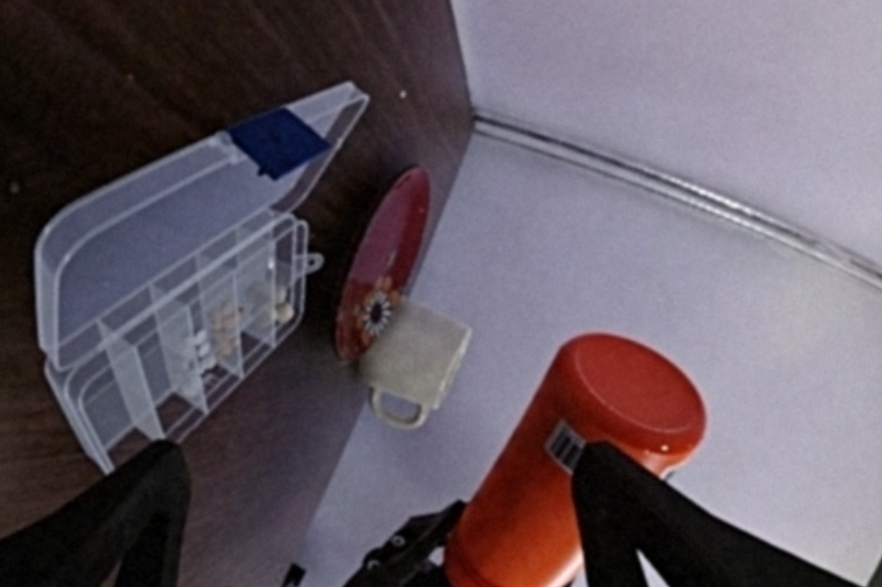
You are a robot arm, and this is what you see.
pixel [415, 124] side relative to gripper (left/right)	right
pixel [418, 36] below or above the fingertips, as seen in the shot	above
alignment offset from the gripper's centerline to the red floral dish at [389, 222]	right 0.7 cm, down 5.9 cm
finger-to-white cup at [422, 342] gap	34.7 cm
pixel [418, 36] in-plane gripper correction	right 2.7 cm, up 7.9 cm
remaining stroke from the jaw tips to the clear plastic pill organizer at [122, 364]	5.0 cm
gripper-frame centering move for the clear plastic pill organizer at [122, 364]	left 8.8 cm, down 1.7 cm
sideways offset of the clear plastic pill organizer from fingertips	left 8.8 cm
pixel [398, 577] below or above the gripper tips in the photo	below
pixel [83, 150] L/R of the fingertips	left
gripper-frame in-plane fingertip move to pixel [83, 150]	left 8.4 cm, up 5.7 cm
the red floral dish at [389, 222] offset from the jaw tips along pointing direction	27.3 cm
